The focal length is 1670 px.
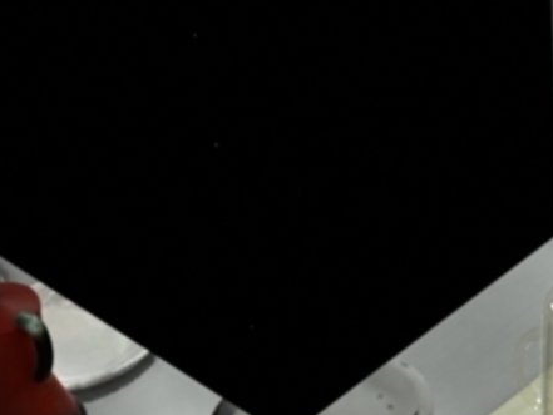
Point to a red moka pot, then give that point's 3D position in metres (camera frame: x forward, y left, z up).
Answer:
(21, 375), at (1.866, 0.284, -0.187)

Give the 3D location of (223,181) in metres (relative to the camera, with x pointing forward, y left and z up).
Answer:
(1.110, 0.035, 0.017)

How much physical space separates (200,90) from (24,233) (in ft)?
1.238

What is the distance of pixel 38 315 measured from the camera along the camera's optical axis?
1842 mm

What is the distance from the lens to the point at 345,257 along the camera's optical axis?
1.202 metres

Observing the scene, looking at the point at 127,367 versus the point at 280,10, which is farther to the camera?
the point at 127,367

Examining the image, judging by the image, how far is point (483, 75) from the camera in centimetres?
123.8

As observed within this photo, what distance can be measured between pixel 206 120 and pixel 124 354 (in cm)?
105.9

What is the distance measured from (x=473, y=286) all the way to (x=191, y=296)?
24.0cm

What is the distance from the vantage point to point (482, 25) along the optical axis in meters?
1.216

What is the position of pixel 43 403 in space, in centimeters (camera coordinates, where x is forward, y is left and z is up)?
(189.8, 26.5, -22.2)

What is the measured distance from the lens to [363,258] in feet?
3.990

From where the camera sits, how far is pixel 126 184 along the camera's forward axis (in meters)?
1.220

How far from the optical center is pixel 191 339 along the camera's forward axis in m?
1.265

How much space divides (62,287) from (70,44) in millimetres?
290

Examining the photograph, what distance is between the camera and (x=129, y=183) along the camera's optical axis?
3.983 ft
